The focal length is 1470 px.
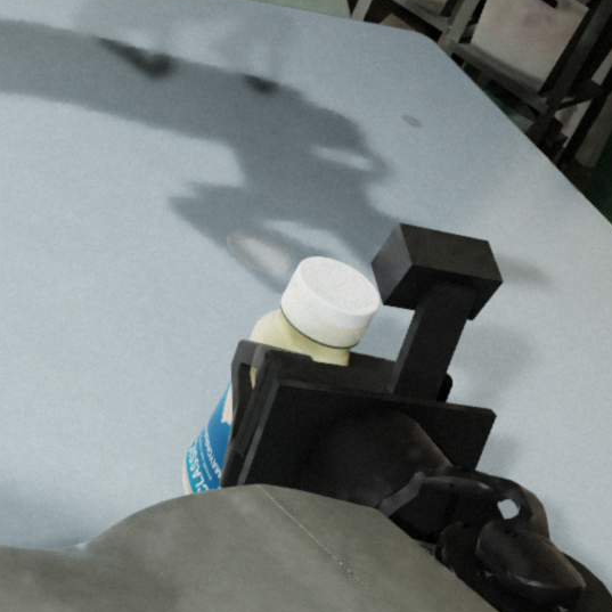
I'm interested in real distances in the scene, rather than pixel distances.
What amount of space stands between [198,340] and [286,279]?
4.48 inches

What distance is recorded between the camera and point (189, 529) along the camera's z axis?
0.410 metres

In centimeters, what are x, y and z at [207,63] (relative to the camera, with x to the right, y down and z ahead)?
(-7.8, -19.4, 116.8)

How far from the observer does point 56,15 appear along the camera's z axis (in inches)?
44.11

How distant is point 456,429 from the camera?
0.613m

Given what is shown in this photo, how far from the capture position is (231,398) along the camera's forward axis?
684mm

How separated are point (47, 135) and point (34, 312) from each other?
0.199 m

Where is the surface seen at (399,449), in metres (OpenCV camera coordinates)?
(0.036, 0.055, 0.567)

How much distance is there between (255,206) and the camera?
3.312ft

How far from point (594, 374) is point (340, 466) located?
0.487 meters

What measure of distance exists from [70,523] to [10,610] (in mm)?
362

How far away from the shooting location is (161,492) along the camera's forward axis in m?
0.734

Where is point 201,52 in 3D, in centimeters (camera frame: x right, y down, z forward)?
(-8.4, -20.4, 117.8)

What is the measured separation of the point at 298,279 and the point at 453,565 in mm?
193

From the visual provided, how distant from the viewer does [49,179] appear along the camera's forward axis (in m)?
0.925

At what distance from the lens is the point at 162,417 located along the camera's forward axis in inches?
30.76

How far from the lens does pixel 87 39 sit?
43.68 inches
